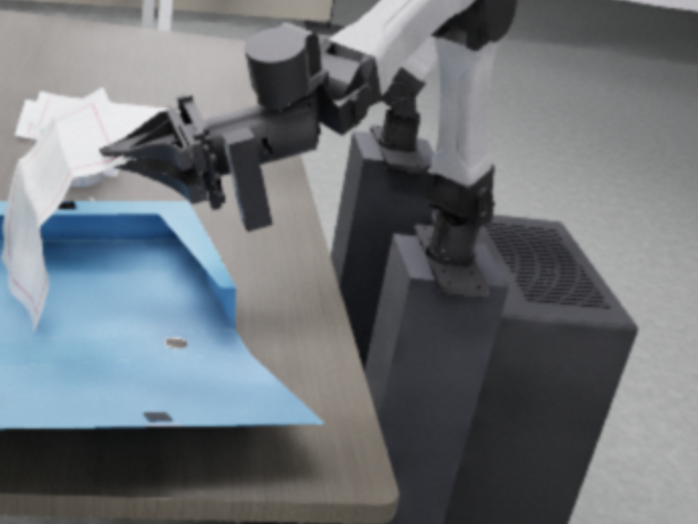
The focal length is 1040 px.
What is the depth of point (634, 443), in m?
2.549
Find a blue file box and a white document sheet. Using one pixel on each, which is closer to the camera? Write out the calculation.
Blue file box: at (143, 293), depth ~ 123.3 cm
White document sheet: at (61, 161), depth ~ 105.3 cm
Depths: 105.3 < 123.3
Closer to the camera: white document sheet
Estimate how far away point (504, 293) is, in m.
1.432
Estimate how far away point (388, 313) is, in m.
1.510
